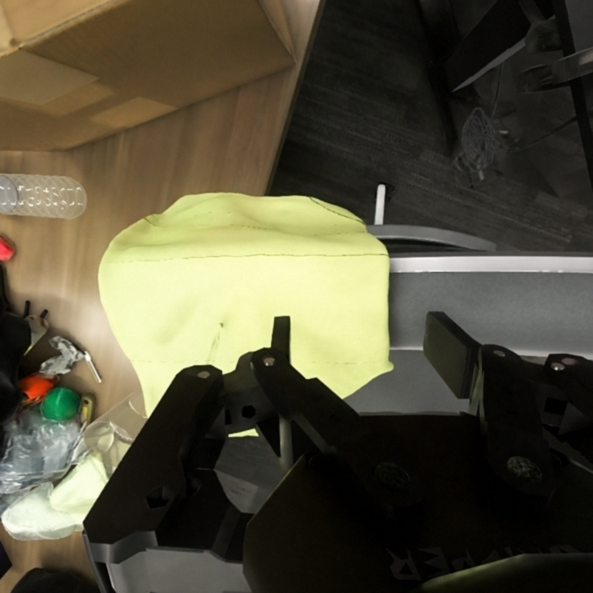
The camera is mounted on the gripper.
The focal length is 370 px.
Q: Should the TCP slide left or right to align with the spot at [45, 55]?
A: Left.
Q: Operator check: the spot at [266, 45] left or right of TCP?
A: Left.
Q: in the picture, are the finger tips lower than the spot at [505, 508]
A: No.
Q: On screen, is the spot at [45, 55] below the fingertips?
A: No.
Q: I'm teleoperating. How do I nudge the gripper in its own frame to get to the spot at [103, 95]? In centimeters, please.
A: Left: 21.7 centimetres, up: 13.7 centimetres and forward: 26.0 centimetres.
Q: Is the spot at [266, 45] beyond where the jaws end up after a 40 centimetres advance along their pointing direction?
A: No.
